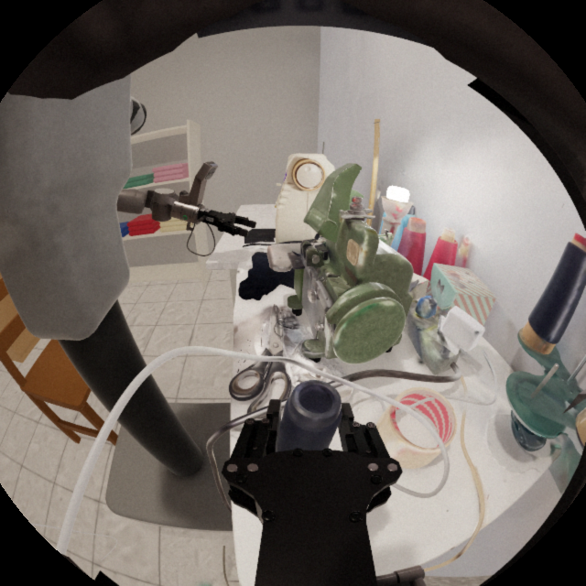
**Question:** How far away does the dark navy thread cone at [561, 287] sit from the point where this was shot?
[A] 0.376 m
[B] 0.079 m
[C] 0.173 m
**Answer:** [C]

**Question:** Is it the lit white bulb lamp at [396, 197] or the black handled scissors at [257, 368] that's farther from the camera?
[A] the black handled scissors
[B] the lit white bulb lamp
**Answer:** [B]

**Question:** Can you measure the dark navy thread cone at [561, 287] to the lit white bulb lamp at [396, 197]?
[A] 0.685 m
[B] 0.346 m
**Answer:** [B]

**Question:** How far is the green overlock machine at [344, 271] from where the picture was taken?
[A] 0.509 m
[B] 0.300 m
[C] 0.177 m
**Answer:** [B]

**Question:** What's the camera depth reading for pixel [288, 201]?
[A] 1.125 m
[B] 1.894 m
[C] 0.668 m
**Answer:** [C]

